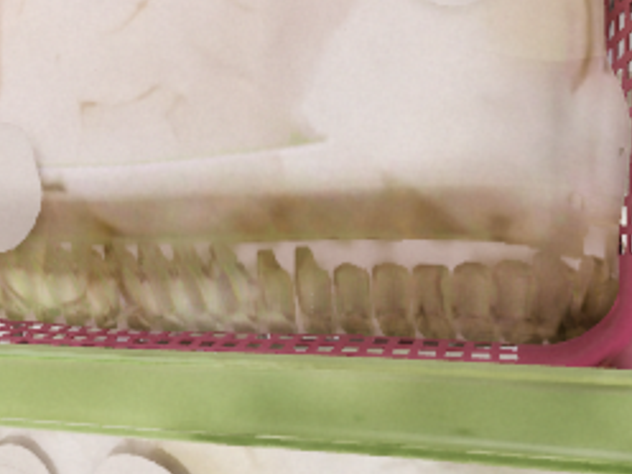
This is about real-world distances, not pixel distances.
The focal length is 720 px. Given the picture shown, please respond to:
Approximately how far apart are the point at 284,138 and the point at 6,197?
0.14 meters

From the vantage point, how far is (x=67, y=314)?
0.36m

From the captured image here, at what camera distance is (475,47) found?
0.33 meters

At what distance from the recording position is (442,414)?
0.578ft

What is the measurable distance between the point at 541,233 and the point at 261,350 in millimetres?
128

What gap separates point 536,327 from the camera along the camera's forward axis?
0.972 feet

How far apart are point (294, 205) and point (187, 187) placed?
0.05 m

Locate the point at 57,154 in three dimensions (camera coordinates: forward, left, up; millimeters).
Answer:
(359, 125, 39)

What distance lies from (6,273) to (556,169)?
27.3 centimetres

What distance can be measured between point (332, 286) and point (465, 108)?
98mm

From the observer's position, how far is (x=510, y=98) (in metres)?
0.32

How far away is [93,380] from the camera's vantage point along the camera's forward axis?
203mm

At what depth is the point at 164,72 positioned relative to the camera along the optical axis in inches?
13.68

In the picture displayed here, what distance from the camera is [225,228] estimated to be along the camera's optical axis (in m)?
0.34

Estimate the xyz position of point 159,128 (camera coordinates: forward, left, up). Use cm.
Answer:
(34.6, 7.3, 4.9)

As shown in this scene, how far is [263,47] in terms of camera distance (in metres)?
0.35

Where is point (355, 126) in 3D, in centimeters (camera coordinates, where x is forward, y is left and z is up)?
(33.7, -1.8, 5.0)
